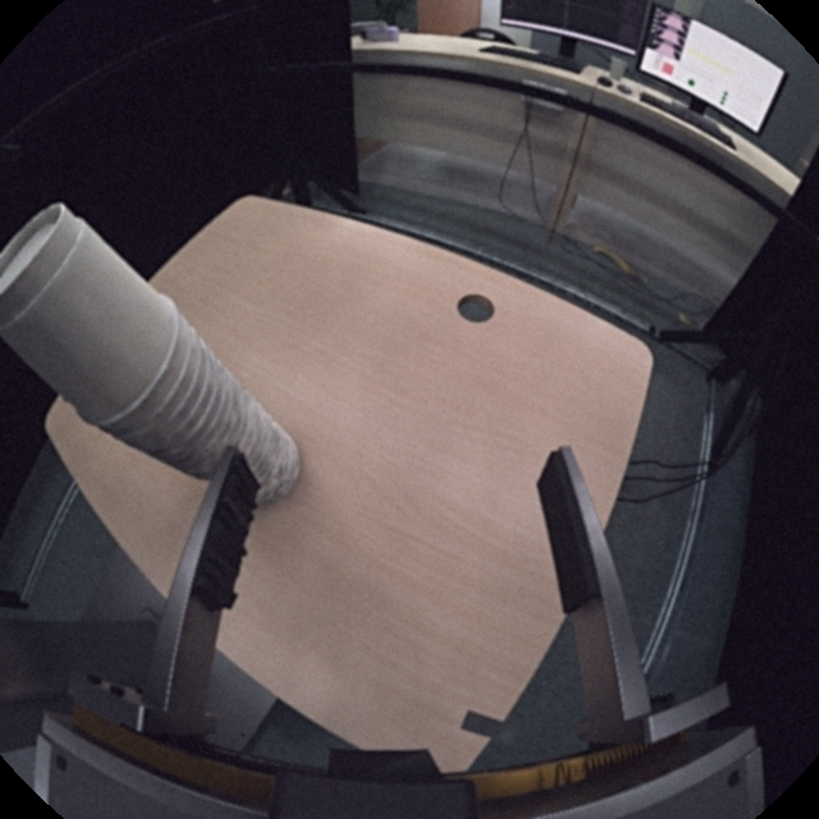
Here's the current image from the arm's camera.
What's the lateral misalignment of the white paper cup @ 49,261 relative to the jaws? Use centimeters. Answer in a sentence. The horizontal offset in the image from the tool tip to the white paper cup @ 49,261 is 13.6 centimeters left.
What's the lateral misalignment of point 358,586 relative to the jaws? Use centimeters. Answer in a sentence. The horizontal offset in the image from the tool tip to point 358,586 is 4.5 centimeters left.
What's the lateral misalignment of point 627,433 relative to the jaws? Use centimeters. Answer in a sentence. The horizontal offset in the image from the tool tip to point 627,433 is 26.2 centimeters right.
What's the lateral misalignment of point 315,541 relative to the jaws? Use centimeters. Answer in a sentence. The horizontal offset in the image from the tool tip to point 315,541 is 9.1 centimeters left.
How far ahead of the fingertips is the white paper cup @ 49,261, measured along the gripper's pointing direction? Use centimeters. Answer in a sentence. Projected onto the approach axis, the distance from the fingertips to the white paper cup @ 49,261 comes to 3.2 centimeters.
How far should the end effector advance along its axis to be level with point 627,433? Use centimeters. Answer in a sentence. The approach-axis offset between the TCP and point 627,433 is 18.5 centimeters.
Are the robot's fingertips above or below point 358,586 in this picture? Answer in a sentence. The robot's fingertips appear above point 358,586 in the picture.
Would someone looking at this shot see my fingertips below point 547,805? No.
